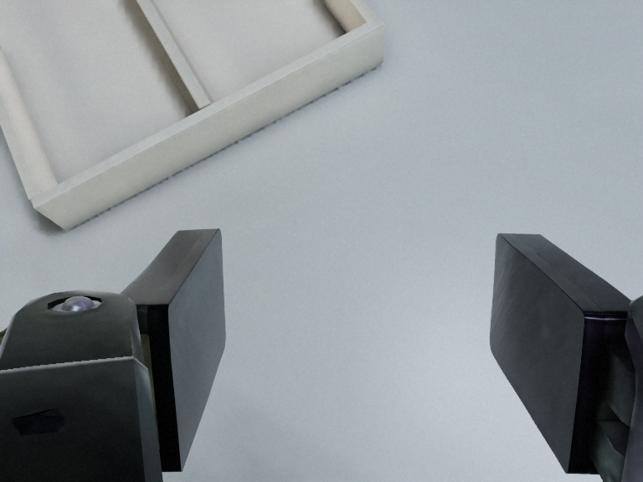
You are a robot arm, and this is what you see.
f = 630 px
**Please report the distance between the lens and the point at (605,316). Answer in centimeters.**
7.0 cm

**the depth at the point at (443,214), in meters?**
0.282 m

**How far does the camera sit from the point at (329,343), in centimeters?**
26.4 cm

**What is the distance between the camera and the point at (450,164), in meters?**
0.292 m

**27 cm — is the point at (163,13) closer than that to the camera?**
no

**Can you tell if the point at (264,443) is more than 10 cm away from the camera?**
yes

